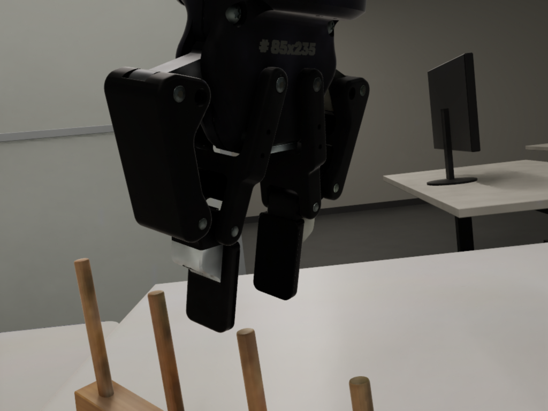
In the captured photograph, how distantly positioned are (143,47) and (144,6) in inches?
3.99

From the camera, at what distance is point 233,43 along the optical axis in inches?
8.27

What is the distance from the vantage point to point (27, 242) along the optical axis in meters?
1.34

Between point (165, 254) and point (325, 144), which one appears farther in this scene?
point (165, 254)

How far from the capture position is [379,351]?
0.63m

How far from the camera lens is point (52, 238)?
1371 millimetres

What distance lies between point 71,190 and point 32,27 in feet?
1.20

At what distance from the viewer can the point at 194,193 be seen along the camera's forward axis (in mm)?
207

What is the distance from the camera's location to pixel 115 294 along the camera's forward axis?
1465 mm

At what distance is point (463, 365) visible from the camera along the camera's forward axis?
56.9 cm

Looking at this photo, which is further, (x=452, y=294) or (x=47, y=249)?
(x=47, y=249)

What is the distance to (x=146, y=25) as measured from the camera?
150.7 cm

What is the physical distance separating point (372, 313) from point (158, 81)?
0.62 m

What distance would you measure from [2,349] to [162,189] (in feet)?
2.28

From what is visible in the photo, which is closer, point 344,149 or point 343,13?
point 343,13

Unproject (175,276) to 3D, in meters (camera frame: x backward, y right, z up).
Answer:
(-1.565, -0.253, -0.181)

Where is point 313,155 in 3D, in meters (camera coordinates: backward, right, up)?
(-0.257, 0.017, 0.021)

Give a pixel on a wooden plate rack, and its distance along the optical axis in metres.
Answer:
[104,386], 0.344 metres
